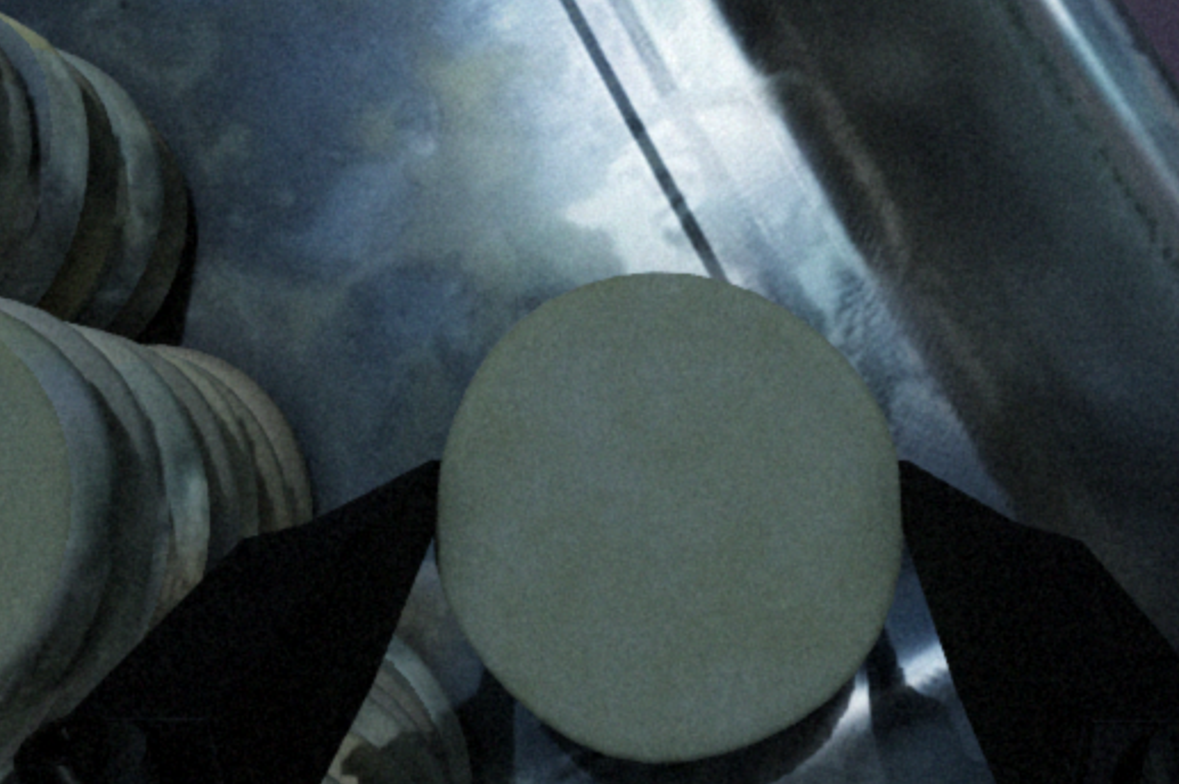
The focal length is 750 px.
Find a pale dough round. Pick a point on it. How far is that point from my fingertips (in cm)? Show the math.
Where the fingertips would meet: pixel (670, 465), depth: about 12.4 cm
Pale dough round: pixel (657, 427), depth: about 11.6 cm
Forward = object depth - fingertip depth = 11.6 - 12.4 = -0.8 cm
Right of the fingertips: about -0.2 cm
Down from the fingertips: about -0.7 cm
Total distance = sqrt(forward^2 + right^2 + down^2) = sqrt((-0.8)^2 + (-0.2)^2 + (-0.7)^2) = 1.1 cm
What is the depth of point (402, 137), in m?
0.17
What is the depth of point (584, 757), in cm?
15.5
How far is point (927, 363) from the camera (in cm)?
16.5
